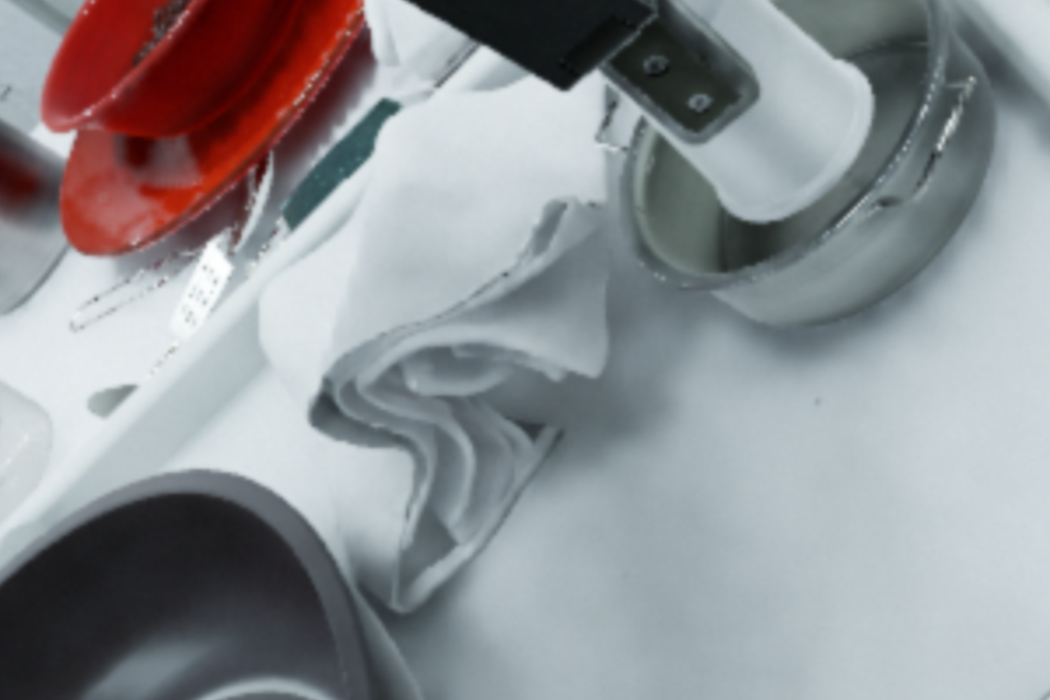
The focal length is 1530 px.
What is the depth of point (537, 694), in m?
0.37
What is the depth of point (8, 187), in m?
0.75
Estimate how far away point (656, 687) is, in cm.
34.7
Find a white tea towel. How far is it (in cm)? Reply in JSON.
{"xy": [477, 281], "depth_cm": 38.8}
